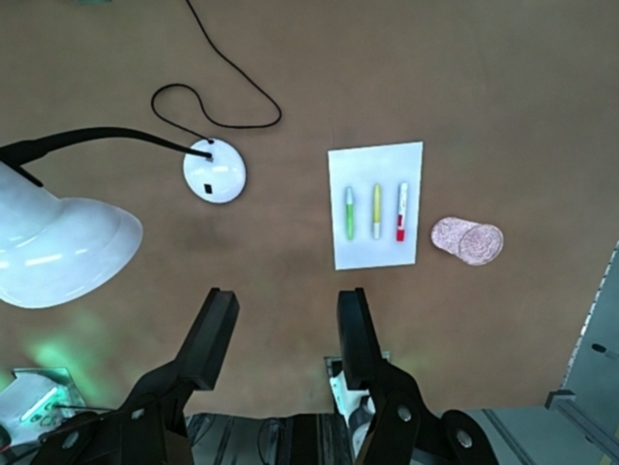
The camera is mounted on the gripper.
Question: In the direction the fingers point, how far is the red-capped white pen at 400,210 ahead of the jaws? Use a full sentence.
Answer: The gripper's remaining advance to be level with the red-capped white pen at 400,210 is 304 millimetres.

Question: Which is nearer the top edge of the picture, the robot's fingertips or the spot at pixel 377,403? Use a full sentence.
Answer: The robot's fingertips are nearer the top of the picture than the spot at pixel 377,403.

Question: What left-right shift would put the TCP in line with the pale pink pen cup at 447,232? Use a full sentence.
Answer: The lateral shift required before the jaws line up with the pale pink pen cup at 447,232 is 330 millimetres to the right.

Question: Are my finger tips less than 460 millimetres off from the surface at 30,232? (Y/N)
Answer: Y.

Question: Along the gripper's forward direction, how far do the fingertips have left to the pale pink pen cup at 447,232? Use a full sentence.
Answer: The along-axis distance from the fingertips to the pale pink pen cup at 447,232 works out to 257 millimetres.

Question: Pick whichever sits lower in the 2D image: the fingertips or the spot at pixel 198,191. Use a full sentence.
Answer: In the 2D image, the fingertips appear lower than the spot at pixel 198,191.

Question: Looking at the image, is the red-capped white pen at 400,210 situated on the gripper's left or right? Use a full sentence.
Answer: Horizontally, the red-capped white pen at 400,210 is offset from the gripper to the right.

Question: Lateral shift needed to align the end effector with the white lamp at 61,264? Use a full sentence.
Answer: For the fingers to line up with the white lamp at 61,264, the hand should shift 187 millimetres to the left.

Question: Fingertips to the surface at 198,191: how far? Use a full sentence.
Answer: The Euclidean distance from the gripper fingertips to the surface at 198,191 is 393 millimetres.

